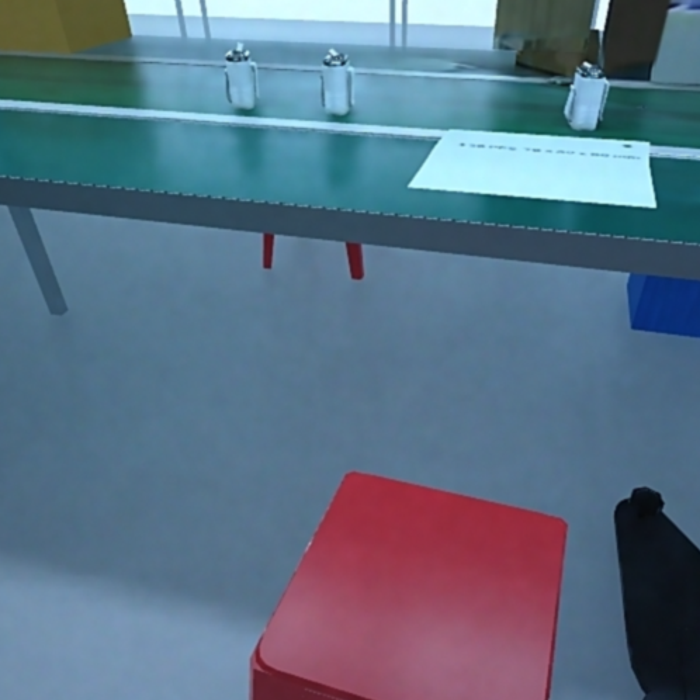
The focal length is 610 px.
the white canister at (x=243, y=75)-the point at (x=485, y=522) closer to camera: The point at (x=485, y=522)
the white canister at (x=243, y=75) ↔ the point at (x=496, y=509) distance: 32.8 inches
the white paper at (x=617, y=173) to the red stool at (x=413, y=638) straight line: 25.1 inches
the red stool at (x=413, y=638) camera range: 22.6 inches
true distance the point at (x=678, y=592) to the point at (x=353, y=662): 30.3 inches
the white paper at (x=617, y=173) camera depth: 31.9 inches
